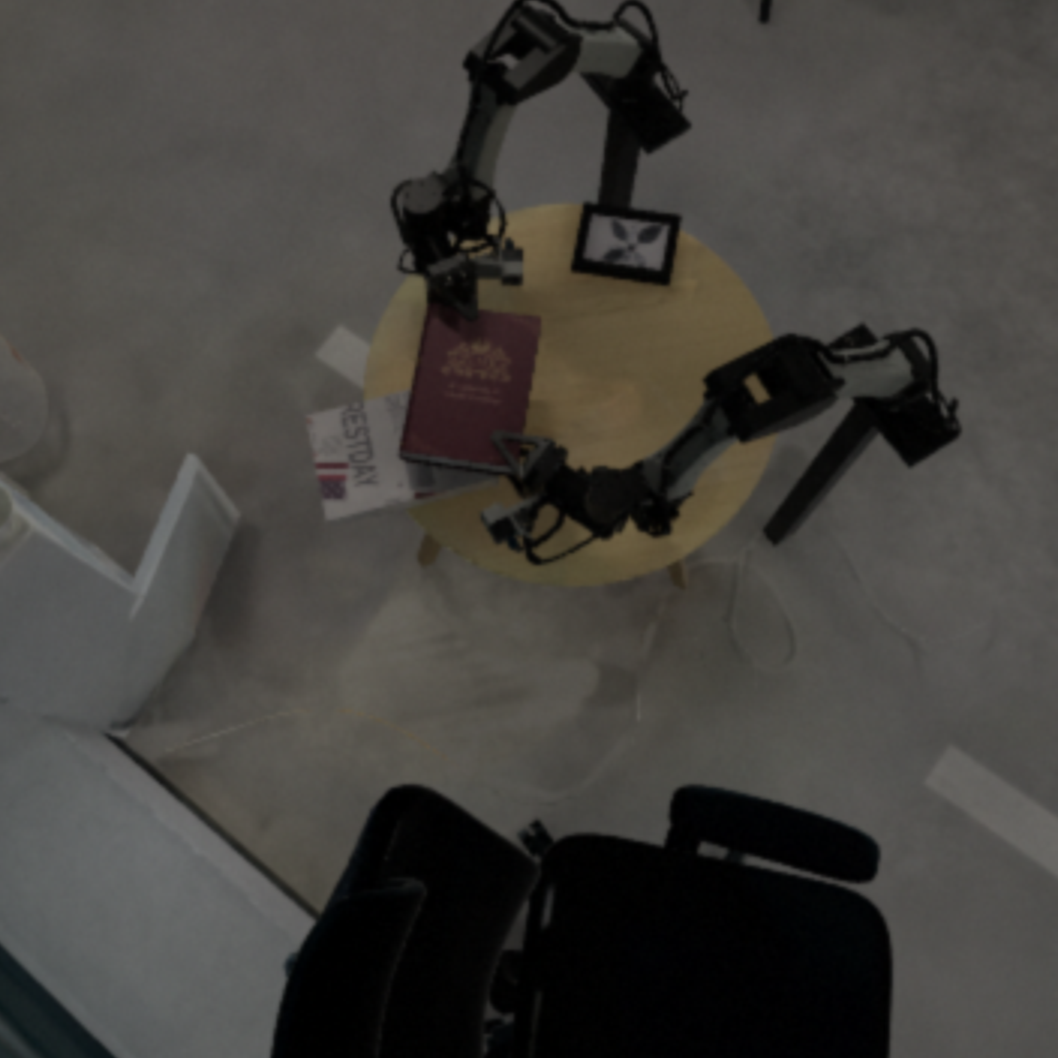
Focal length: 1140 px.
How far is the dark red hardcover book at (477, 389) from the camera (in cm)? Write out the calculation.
Physical size ≈ 16.2 cm
Opposite edges: (412, 379), (528, 398)
Apparent size = √((528 − 412)² + (398 − 379)²) = 118 px
Distance from the camera = focal length × physical size ÷ apparent size = 1140 × 16.2 ÷ 118 = 156.5 cm
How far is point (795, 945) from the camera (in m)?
1.648
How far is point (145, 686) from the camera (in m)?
2.290
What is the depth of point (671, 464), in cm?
142.9
